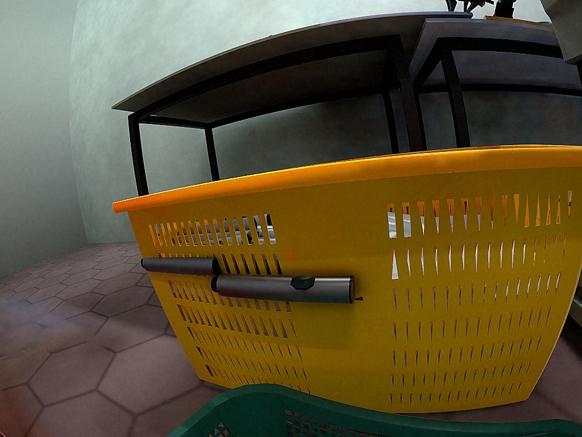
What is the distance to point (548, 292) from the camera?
0.535 feet

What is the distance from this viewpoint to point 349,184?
0.684 ft

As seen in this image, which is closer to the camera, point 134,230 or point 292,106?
point 134,230

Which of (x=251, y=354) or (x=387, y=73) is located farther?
(x=387, y=73)

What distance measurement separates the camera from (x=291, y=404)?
229mm

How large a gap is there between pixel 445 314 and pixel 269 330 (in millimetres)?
191

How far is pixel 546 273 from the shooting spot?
0.528 ft

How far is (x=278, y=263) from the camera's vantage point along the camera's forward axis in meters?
0.26

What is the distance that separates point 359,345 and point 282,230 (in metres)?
0.15

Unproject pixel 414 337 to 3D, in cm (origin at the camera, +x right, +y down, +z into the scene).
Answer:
(12.2, 11.8, 22.7)

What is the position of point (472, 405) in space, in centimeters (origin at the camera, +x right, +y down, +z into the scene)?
(23.1, 23.9, 22.3)

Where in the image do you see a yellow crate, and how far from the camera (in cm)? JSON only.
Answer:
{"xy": [307, 230], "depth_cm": 23.3}

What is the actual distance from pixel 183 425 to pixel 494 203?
1.141 feet

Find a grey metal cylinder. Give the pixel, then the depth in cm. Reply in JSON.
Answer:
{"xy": [201, 268], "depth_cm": 28.4}

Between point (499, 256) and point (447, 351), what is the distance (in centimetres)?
11.3

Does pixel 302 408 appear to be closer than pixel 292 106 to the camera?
Yes

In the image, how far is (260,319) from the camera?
0.29m

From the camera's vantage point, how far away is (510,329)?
0.613ft

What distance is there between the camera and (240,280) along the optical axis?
0.26 meters
